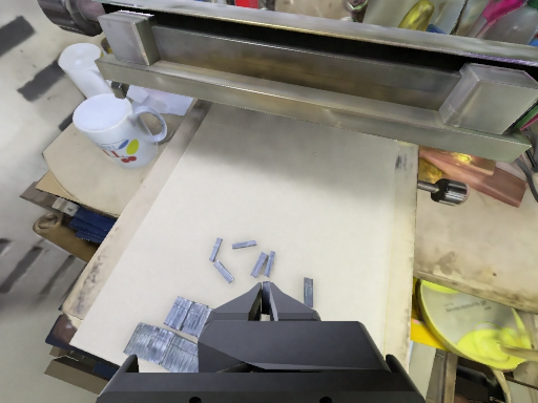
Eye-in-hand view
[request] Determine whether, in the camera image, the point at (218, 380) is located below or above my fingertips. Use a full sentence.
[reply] The point at (218, 380) appears below the fingertips in the camera image.
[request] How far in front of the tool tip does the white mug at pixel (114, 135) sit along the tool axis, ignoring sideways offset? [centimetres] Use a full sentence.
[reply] The forward offset of the white mug at pixel (114, 135) from the gripper's fingertips along the gripper's pointing direction is 18.0 centimetres.
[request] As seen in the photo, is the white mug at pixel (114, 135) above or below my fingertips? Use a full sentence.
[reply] The white mug at pixel (114, 135) appears above the fingertips in the photo.
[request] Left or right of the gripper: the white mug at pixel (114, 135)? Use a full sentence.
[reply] In this image, the white mug at pixel (114, 135) sits on the gripper's left.
